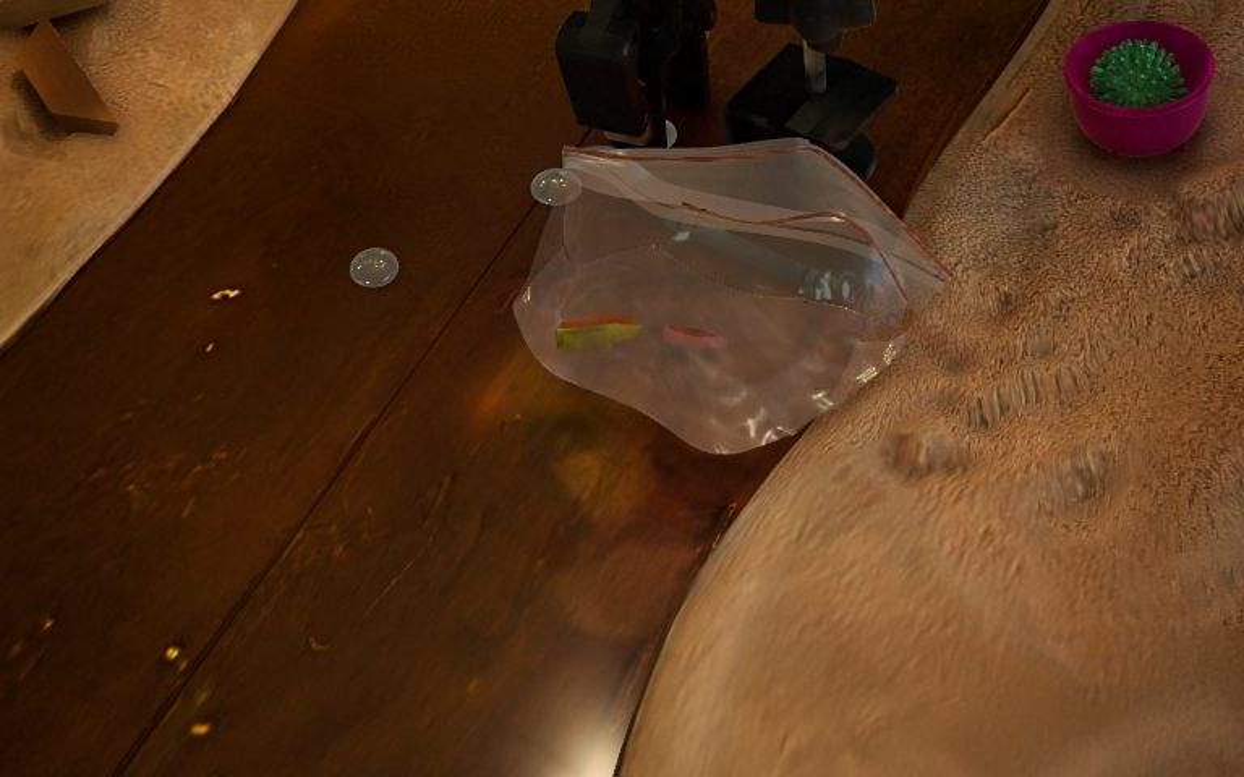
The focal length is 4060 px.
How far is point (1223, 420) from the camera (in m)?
1.503
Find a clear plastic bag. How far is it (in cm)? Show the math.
Position in the image: (804, 250)
Opposite edges: (557, 194), (889, 364)
Size in the image = sqrt((889 - 557)^2 + (364 - 194)^2) = 373 px
Actual size ≈ 14.6 cm
Depth = focal length * actual size / size in the image = 4060 * 14.6 / 373 = 158.9 cm
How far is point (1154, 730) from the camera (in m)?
1.396
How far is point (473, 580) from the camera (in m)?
1.481
